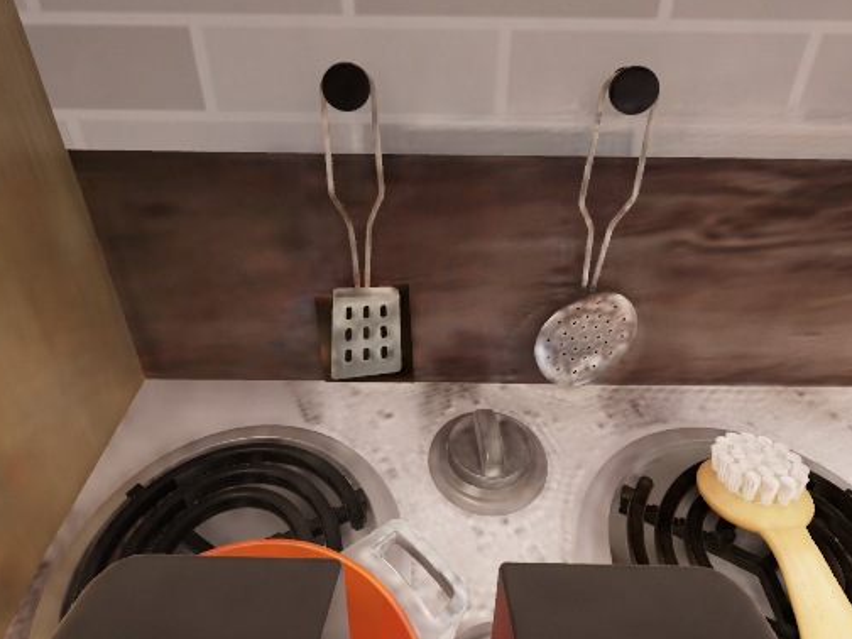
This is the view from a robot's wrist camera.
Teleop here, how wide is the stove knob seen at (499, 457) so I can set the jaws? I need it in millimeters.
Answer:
About 37 mm, judging by the image.
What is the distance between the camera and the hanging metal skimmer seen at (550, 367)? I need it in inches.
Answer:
Around 11.2 in.
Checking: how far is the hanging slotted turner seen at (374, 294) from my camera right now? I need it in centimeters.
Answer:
Roughly 27.2 cm.
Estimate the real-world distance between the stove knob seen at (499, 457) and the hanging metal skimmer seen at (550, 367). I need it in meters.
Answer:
Looks like 0.050 m.
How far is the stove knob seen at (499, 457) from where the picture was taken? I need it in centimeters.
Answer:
Close to 25.6 cm.
